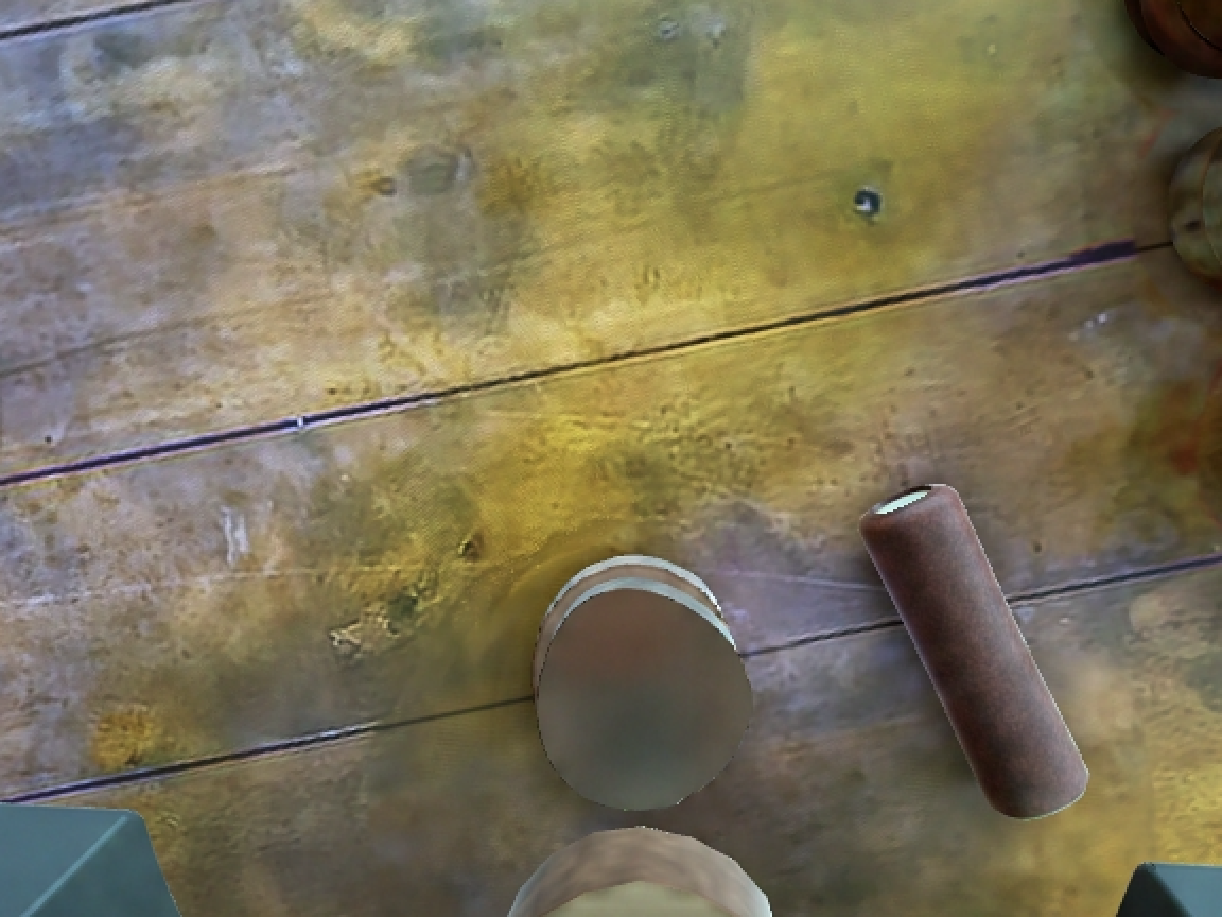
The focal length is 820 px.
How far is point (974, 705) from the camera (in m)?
0.251
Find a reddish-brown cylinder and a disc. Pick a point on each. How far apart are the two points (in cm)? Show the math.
Reddish-brown cylinder: pixel (932, 555), depth ≈ 24.7 cm
Disc: pixel (643, 659), depth ≈ 23.9 cm
Gap in the image plane ≈ 9.2 cm
Depth gap = 24.7 - 23.9 = 0.8 cm
Total distance = √(gap in the image plane² + depth gap²) = √(9.2² + 0.8²) = 9.2 cm
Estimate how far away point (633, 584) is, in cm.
24.3
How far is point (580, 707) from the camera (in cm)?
24.0
